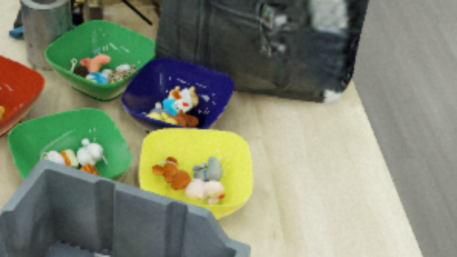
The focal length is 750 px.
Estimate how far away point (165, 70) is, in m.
1.562
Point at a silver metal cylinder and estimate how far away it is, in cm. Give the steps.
Position in the image: (53, 14)
Opposite edges: (23, 28), (72, 25)
Apparent size = sqrt((72 - 23)^2 + (28 - 25)^2) = 49 px
Physical size: about 10.1 cm
Distance from the camera = focal length * physical size / apparent size = 750 * 10.1 / 49 = 154.6 cm
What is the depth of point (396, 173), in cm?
277.2
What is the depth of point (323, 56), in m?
1.514
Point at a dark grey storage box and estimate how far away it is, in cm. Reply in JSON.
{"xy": [299, 19], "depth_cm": 142.1}
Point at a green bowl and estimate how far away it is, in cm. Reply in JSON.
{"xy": [94, 37], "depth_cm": 165.1}
